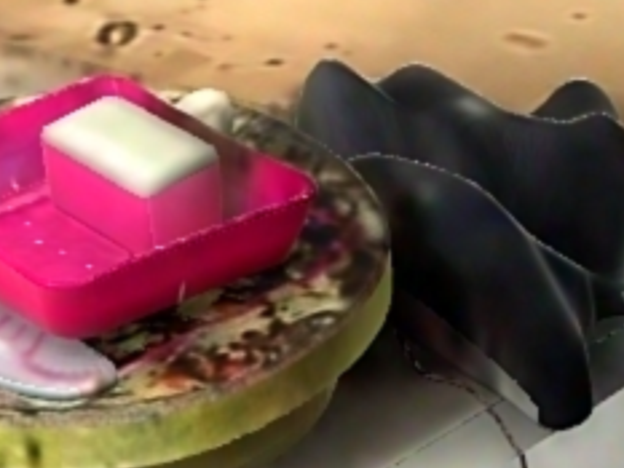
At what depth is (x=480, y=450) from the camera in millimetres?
1205

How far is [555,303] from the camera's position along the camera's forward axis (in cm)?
122.1

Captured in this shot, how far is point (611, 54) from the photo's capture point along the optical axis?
1331 millimetres

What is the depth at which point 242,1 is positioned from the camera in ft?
4.511

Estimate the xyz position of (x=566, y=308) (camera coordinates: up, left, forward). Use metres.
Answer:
(-0.023, -0.079, 1.226)

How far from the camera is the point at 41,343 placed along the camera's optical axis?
3.800 ft

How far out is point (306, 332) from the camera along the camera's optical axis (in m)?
1.173

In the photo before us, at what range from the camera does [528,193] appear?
1.267m

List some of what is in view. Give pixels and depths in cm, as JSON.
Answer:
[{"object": "dark rag", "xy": [520, 223], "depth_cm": 127.1}]

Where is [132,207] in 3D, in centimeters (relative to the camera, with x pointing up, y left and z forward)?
(0.8, 5.4, 118.9)

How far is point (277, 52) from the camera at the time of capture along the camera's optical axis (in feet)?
4.406
